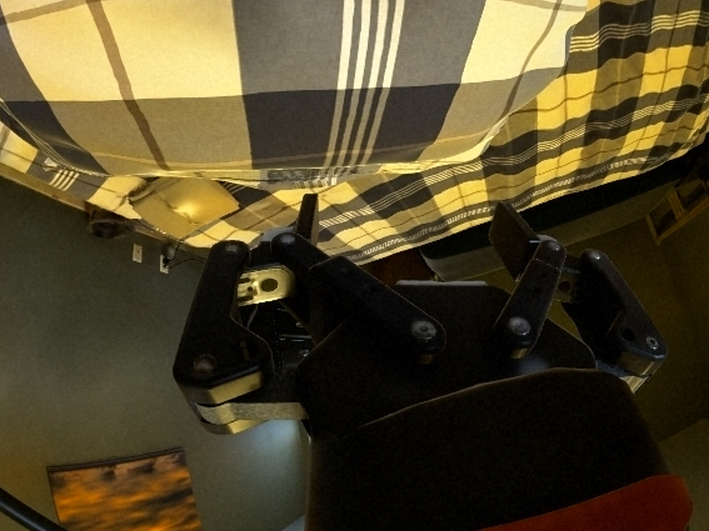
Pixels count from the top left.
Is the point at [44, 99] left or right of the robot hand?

left

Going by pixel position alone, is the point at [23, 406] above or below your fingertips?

below

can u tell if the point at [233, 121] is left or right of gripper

left

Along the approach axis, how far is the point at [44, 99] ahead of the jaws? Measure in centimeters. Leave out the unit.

3.8

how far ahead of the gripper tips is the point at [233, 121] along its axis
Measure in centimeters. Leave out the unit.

7.3

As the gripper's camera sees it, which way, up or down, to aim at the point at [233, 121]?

up

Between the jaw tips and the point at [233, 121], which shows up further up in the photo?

the point at [233, 121]

